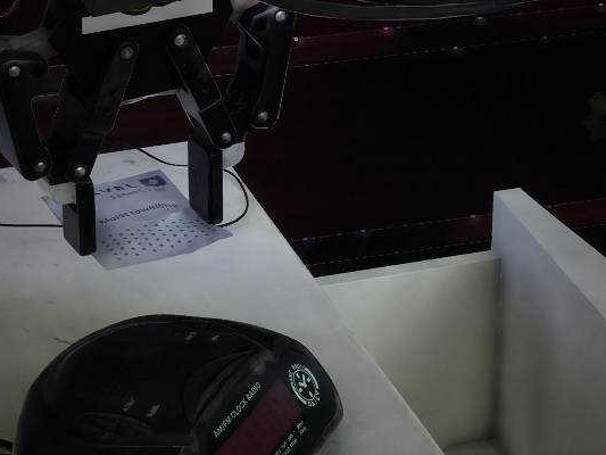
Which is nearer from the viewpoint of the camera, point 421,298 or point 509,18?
point 421,298

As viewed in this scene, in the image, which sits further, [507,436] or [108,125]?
[507,436]

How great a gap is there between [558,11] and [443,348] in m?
0.694

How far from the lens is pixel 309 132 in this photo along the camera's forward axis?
2.078 m

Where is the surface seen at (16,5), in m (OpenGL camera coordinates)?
(-0.202, 0.156, -1.943)

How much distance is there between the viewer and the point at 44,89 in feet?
6.533

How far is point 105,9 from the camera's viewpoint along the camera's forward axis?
41.53 inches

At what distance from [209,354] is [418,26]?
988 mm

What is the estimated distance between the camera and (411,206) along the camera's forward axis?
2.136 metres

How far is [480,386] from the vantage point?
1.479 meters

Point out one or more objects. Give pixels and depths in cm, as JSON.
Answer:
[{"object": "flat square packet", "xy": [165, 214], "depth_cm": 123.1}]

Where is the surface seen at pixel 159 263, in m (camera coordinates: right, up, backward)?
(-0.067, -0.017, -1.286)

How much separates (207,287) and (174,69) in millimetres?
126

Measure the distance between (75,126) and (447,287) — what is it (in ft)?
1.069

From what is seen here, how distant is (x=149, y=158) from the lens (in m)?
1.384

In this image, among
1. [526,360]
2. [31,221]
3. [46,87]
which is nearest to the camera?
[31,221]

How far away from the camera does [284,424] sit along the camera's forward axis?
110.9cm

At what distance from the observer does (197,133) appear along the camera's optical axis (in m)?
1.223
